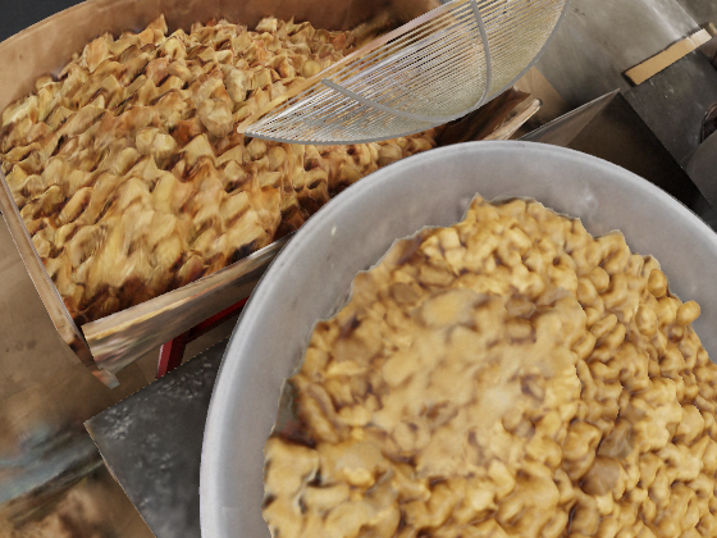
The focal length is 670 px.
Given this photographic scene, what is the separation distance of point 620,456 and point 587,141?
43.9cm

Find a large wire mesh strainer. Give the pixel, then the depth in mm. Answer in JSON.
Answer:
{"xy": [496, 83], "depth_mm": 401}

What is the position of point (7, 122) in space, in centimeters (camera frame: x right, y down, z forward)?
(-34.7, -13.9, 58.0)

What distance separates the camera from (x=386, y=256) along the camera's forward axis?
564 mm

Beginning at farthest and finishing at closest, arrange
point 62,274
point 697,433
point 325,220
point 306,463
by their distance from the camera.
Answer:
point 697,433, point 62,274, point 325,220, point 306,463

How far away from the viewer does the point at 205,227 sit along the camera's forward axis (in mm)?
543

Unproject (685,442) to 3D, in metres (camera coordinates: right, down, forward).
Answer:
(0.318, 0.175, 0.585)

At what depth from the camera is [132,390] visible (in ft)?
2.856

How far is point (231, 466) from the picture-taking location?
16.53 inches

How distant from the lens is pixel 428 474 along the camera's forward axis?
50.1cm

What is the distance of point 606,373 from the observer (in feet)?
1.905

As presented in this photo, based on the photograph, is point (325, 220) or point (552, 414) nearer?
point (325, 220)

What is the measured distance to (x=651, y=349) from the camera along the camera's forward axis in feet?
2.011

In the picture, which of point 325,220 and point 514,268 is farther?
point 514,268

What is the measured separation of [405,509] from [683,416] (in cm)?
30.4

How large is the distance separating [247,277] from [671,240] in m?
0.434

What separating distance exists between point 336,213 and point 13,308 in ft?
1.987

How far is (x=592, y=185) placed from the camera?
631 millimetres
